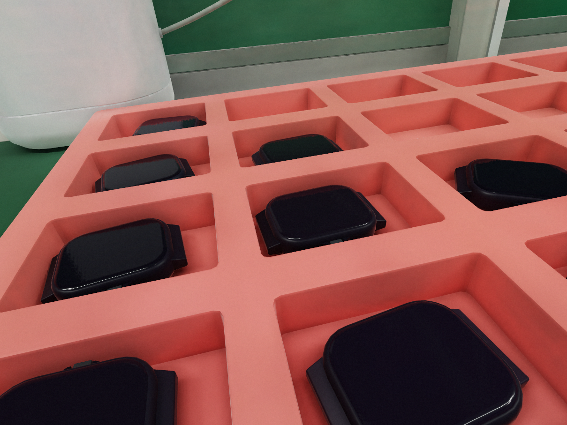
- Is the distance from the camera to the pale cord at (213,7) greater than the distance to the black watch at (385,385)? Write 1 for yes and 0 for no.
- 1
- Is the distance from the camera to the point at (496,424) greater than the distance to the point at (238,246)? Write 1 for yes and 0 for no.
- 0
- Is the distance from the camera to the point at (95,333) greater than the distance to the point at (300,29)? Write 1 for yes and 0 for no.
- 0
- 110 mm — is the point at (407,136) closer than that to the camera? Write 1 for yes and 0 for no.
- 0
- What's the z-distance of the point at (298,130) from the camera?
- 257 mm.
